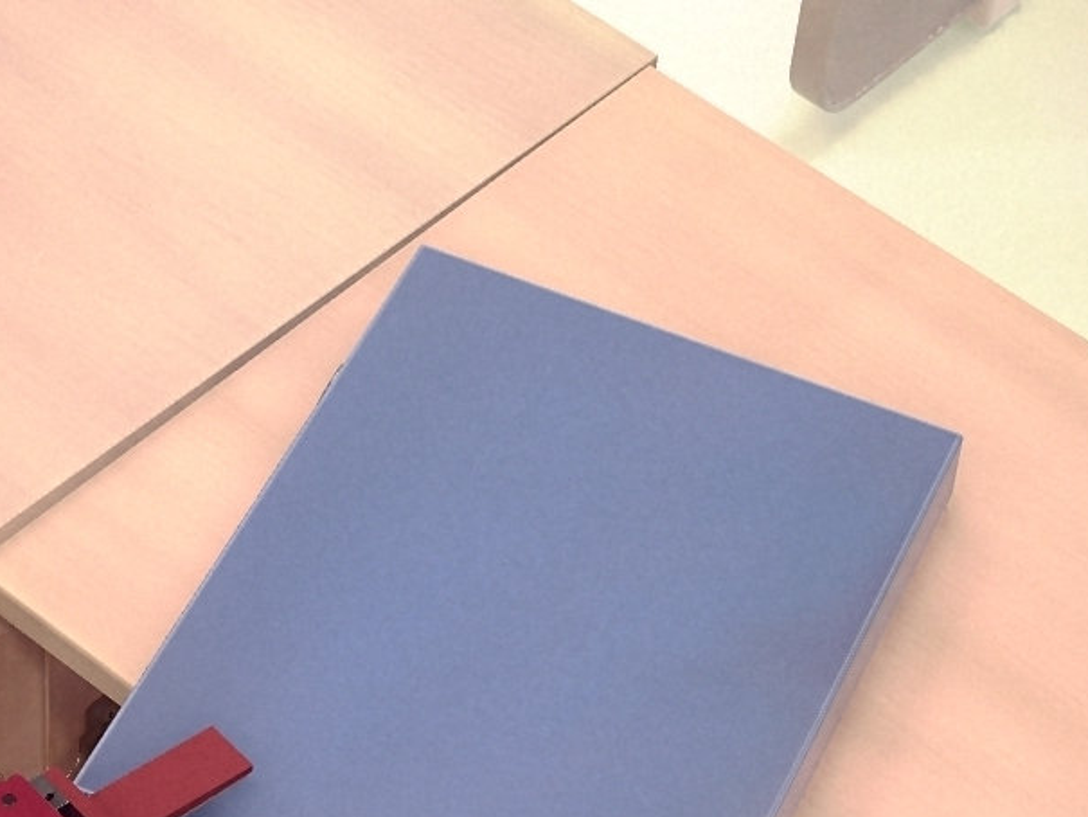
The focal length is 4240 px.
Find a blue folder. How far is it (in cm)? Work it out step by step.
Position in the image: (554, 533)
Edges: (250, 506), (809, 782)
Size in the image = √((809 − 250)² + (782 − 506)²) = 623 px
Actual size ≈ 24.2 cm
Depth = focal length × actual size / size in the image = 4240 × 24.2 / 623 = 164.7 cm
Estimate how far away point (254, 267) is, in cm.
176.8
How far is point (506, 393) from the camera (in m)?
1.68
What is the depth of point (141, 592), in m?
1.65
